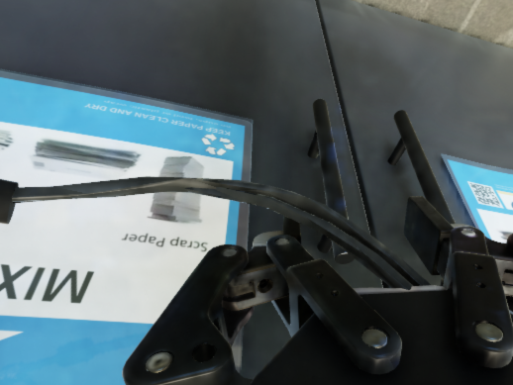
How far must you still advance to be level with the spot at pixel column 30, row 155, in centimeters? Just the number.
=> 6
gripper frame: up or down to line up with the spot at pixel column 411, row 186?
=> down
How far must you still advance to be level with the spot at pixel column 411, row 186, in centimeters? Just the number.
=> 12
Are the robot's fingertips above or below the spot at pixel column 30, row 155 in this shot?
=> Below
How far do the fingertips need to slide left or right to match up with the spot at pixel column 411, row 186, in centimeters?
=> right: 8
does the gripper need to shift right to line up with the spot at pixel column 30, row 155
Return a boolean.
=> False
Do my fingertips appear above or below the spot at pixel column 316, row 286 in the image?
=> Above
